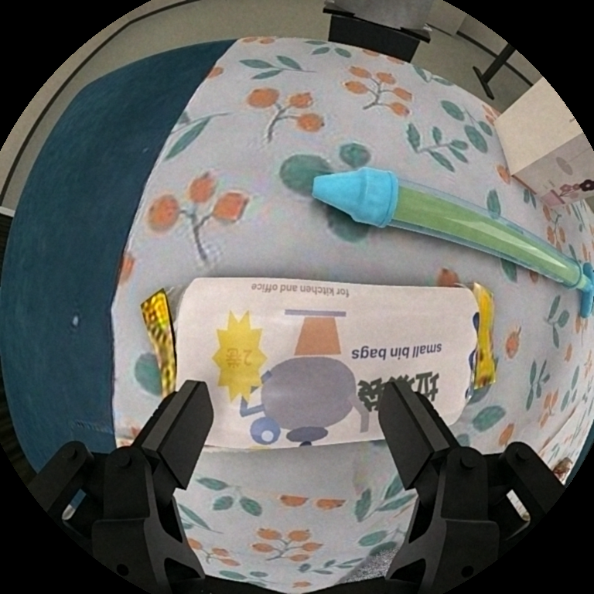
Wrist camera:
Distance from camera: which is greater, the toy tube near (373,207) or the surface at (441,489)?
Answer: The toy tube near (373,207).
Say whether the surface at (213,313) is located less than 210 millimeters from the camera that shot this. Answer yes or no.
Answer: Yes
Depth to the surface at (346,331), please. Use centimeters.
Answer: Approximately 9.9 centimeters.
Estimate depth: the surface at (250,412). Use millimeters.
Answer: About 97 millimeters.
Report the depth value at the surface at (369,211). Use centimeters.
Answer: About 10.6 centimeters.
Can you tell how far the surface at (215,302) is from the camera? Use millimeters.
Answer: Roughly 99 millimeters from the viewpoint.
